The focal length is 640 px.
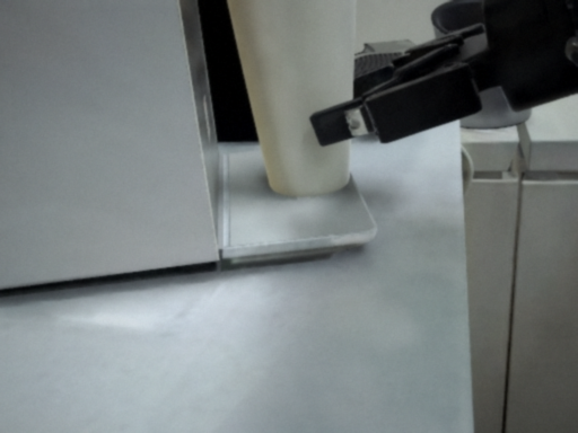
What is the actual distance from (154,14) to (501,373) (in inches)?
38.91

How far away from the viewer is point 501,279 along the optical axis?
105.1 centimetres

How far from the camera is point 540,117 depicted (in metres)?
1.03

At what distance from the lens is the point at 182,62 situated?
0.34 metres

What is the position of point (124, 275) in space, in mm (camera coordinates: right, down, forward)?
(-104, 38, 410)

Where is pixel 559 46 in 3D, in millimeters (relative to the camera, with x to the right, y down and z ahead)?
(145, -91, 347)

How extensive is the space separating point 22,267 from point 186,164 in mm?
120

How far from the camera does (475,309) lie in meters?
1.09

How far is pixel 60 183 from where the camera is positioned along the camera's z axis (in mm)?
367

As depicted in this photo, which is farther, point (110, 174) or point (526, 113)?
point (526, 113)

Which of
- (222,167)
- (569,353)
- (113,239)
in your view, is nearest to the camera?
(113,239)

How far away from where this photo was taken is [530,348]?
1.10m

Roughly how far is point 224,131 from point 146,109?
28.8 centimetres

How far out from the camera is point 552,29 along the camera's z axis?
0.34 metres

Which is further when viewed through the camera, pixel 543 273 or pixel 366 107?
pixel 543 273

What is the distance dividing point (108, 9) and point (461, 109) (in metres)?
0.19

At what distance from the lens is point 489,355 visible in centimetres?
112.0
